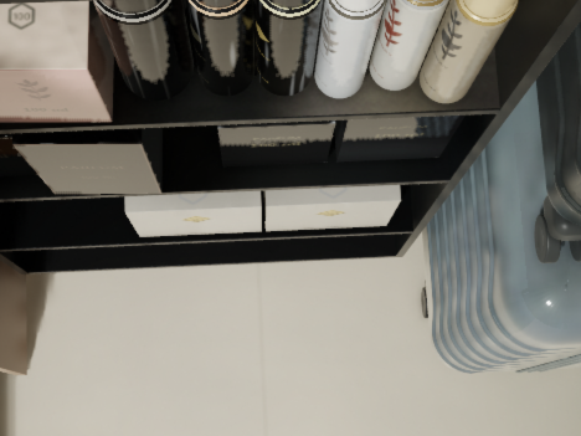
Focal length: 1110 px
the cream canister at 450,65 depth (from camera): 0.84 m
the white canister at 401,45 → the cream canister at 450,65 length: 0.04 m
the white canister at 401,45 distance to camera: 0.82 m
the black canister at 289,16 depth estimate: 0.75 m
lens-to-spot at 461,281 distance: 1.35 m
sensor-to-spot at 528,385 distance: 1.70 m
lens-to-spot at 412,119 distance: 1.03 m
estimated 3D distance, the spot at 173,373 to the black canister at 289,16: 1.03 m
